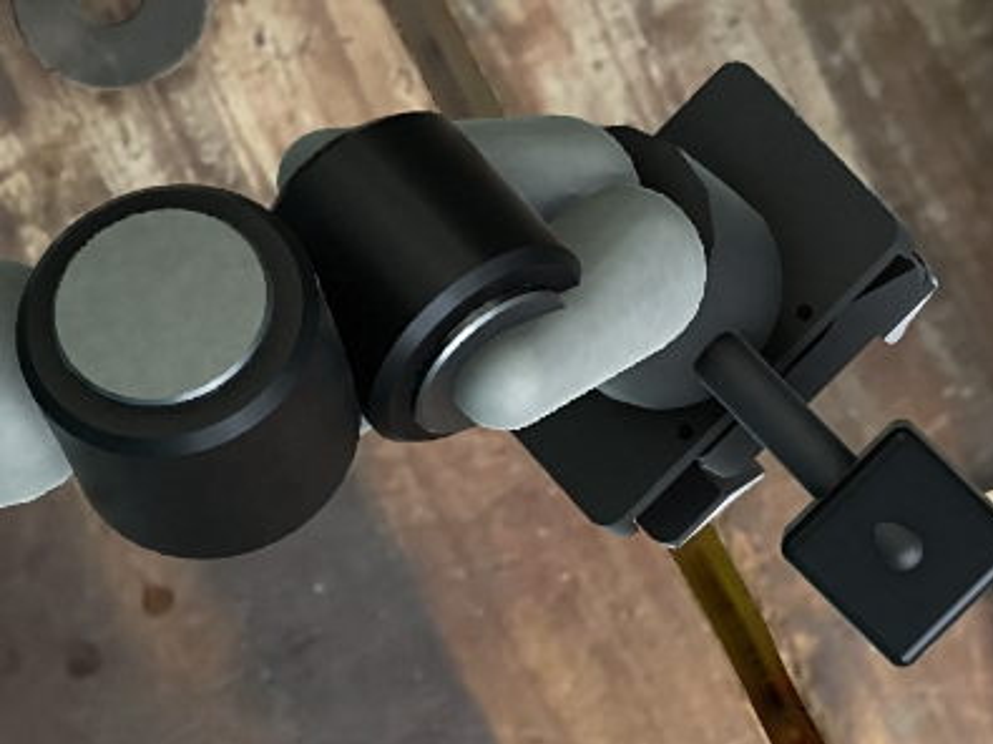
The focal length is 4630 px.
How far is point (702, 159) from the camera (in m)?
1.10
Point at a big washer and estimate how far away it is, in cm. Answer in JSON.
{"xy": [111, 61], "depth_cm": 125.4}
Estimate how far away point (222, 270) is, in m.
0.95
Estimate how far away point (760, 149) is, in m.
1.10
